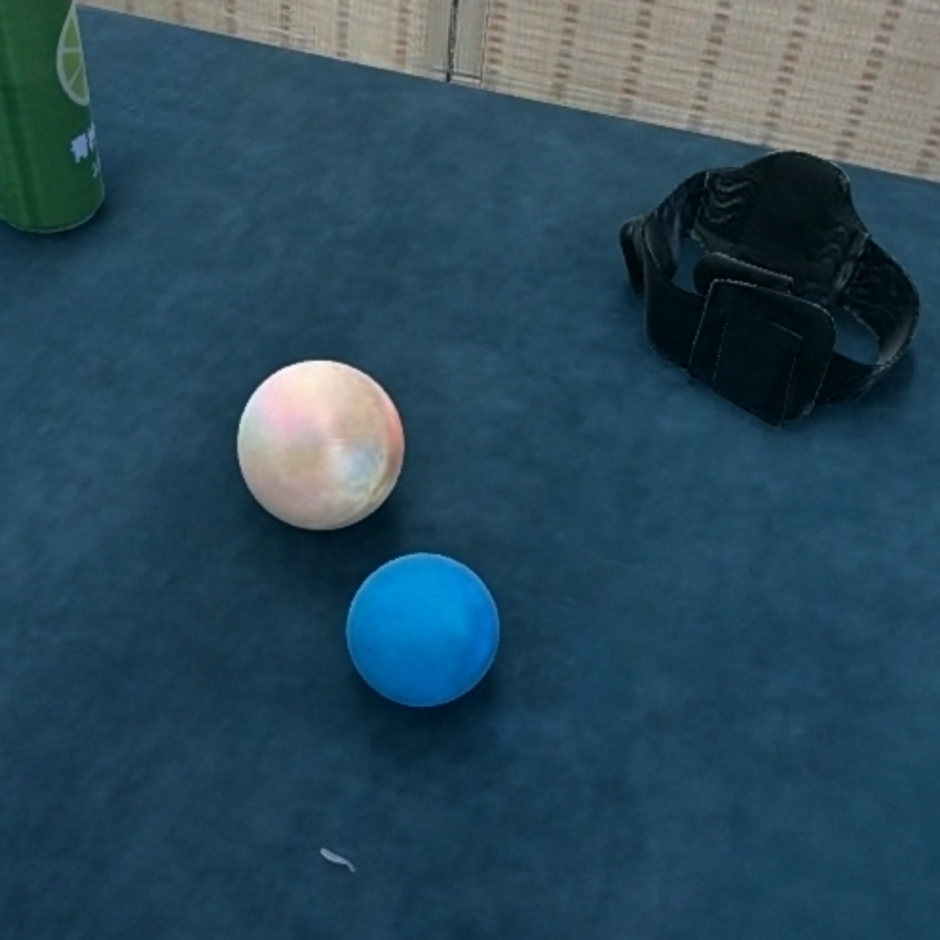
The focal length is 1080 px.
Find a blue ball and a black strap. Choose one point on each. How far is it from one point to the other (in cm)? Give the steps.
Blue ball: pixel (409, 629), depth ≈ 33.8 cm
Black strap: pixel (758, 335), depth ≈ 46.9 cm
Gap across the image ≈ 17.8 cm
Depth gap = 46.9 - 33.8 = 13.1 cm
Total distance = √(gap across the image² + depth gap²) = √(17.8² + 13.1²) = 22.1 cm
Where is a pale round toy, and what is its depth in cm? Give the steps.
Location: (333, 432)
Edges: (320, 361), (320, 529)
Size in the image = 529 - 361 = 168 px
Real size ≈ 6.2 cm
Distance from the camera = focal length × real size / size in the image = 1080 × 6.2 / 168 = 39.9 cm
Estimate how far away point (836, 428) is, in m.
0.486
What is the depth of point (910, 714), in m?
0.377
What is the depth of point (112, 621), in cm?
37.9
